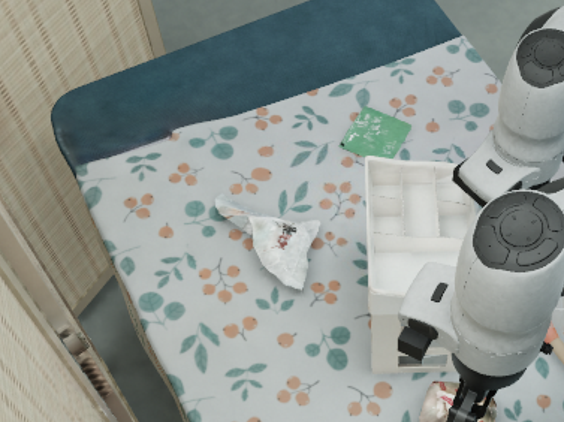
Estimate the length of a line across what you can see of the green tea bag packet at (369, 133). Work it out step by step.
True span ~ 9.3 cm
Edge pixels: (350, 125), (400, 146)
Apparent span = sqrt((400 - 350)**2 + (146 - 125)**2) = 54 px
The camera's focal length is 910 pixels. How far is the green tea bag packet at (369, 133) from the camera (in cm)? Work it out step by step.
Distance = focal length * true span / apparent span = 910 * 9.3 / 54 = 156.7 cm
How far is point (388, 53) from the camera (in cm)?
161.4
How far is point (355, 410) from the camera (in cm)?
129.4
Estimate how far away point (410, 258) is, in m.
1.19
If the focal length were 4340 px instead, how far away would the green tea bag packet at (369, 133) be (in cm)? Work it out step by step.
Distance = focal length * true span / apparent span = 4340 * 9.3 / 54 = 747.4 cm
